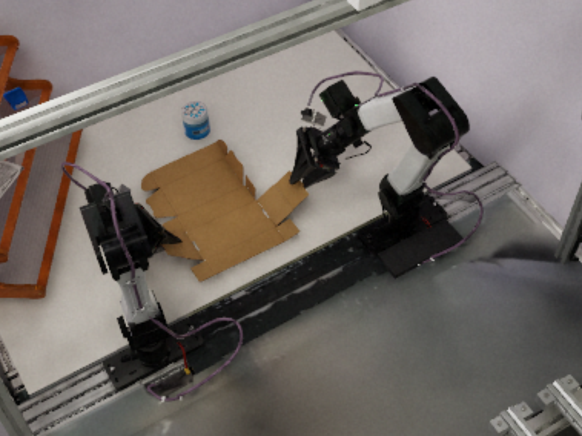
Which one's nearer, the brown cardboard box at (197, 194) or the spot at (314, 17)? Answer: The spot at (314, 17)
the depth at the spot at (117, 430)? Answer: About 1.74 meters
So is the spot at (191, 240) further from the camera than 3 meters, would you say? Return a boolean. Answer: False
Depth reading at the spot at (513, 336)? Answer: About 1.86 meters
